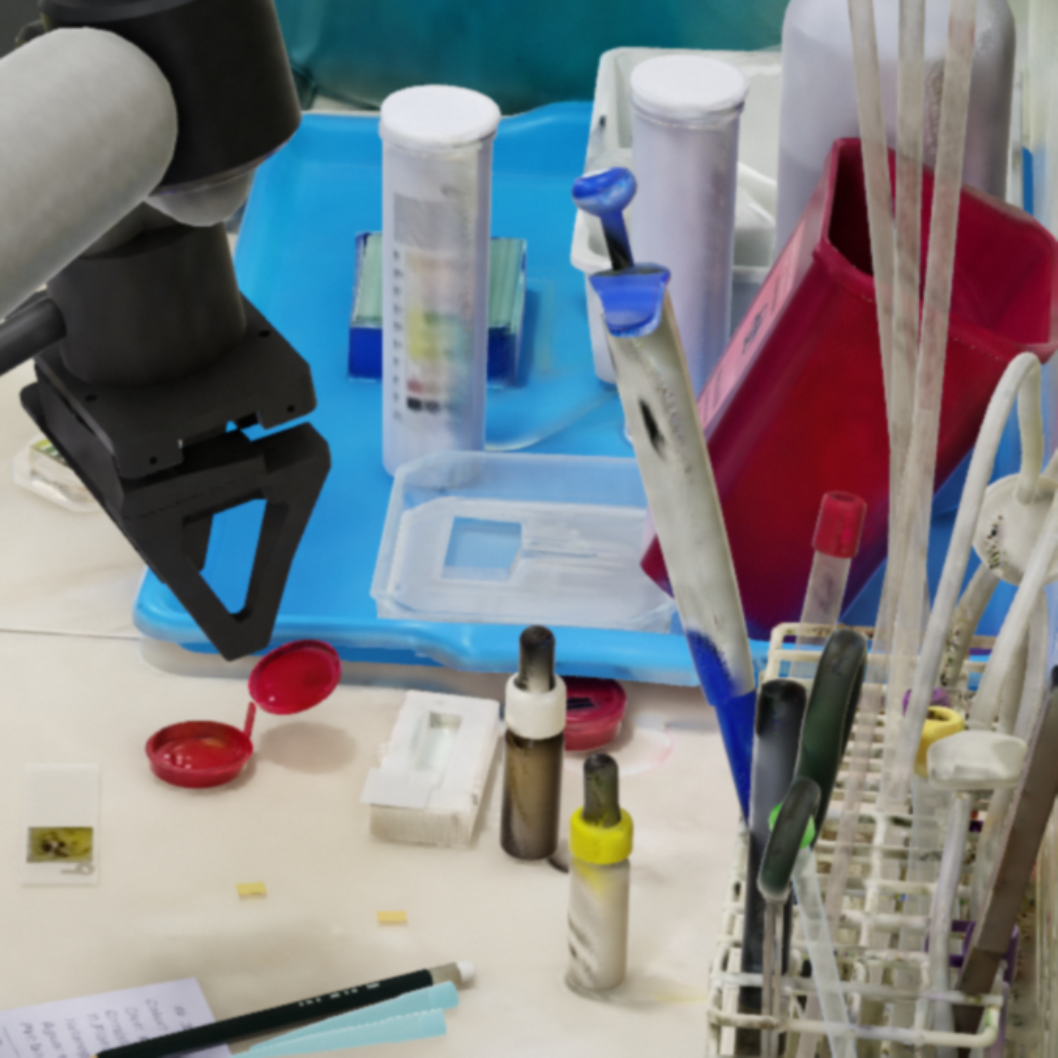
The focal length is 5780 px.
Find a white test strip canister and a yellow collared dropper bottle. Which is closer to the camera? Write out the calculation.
White test strip canister: pixel (433, 291), depth: about 211.0 cm
Yellow collared dropper bottle: pixel (589, 913), depth: about 184.2 cm
Compare the depths: 184.2 < 211.0
Closer: yellow collared dropper bottle
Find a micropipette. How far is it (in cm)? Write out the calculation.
Location: (715, 618)
Opposite edges: (649, 505), (715, 487)
Span in pixels = sqrt((715 - 649)^2 + (505 - 487)^2) = 68 px
True span: about 2.1 cm
Depth = focal length * true span / span in pixels = 5780 * 2.1 / 68 = 178.5 cm
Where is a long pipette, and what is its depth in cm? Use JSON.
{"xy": [908, 3], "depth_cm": 180.3}
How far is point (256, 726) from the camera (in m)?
2.004
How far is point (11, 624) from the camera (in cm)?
206.5
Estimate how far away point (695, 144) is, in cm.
211.3
